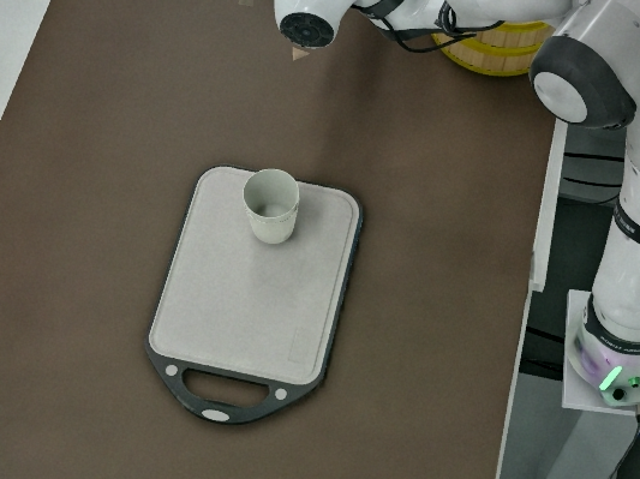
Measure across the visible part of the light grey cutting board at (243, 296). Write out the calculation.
Physical span ~ 24.7 cm
Opposite edges: (164, 277), (337, 320)
Span in the image = sqrt((337 - 164)**2 + (320 - 277)**2) = 178 px
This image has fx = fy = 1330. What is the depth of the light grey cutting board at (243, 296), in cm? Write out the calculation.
Distance = focal length * physical span / span in the image = 1330 * 24.7 / 178 = 184.6 cm
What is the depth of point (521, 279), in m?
1.871
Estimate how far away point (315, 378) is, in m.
1.783
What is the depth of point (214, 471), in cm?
173.4
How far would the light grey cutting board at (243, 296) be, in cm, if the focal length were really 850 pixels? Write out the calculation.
Distance = focal length * physical span / span in the image = 850 * 24.7 / 178 = 117.9 cm
